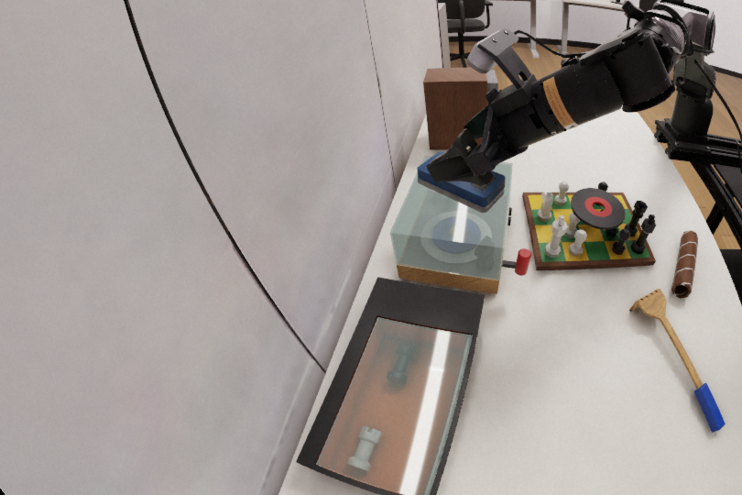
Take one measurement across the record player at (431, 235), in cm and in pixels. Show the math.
True span ≈ 14.0 cm
Edges: (391, 240), (507, 227)
Span in pixels = sqrt((507 - 391)^2 + (240 - 227)^2) = 117 px
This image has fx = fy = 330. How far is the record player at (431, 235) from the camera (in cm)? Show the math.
Depth = focal length * true span / span in pixels = 330 * 14.0 / 117 = 39.5 cm
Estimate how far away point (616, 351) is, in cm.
31.0
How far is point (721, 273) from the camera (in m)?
0.334
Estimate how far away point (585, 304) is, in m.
0.369
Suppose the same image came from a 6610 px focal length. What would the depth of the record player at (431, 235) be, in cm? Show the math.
Depth = focal length * true span / span in pixels = 6610 * 14.0 / 117 = 790.9 cm
